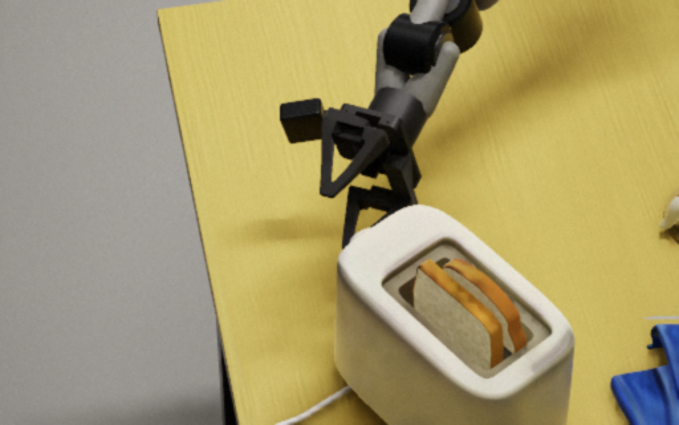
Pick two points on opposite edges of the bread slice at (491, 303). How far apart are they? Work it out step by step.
Real size: about 10.1 cm
Edges: (454, 257), (525, 345)
Apparent size = sqrt((525 - 454)^2 + (345 - 257)^2) = 113 px
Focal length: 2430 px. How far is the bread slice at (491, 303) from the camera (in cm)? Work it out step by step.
Distance = focal length * real size / apparent size = 2430 * 10.1 / 113 = 217.2 cm
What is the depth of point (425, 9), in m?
2.367
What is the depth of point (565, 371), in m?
2.201
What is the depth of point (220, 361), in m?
3.082
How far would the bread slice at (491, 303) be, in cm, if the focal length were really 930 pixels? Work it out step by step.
Distance = focal length * real size / apparent size = 930 * 10.1 / 113 = 83.1 cm
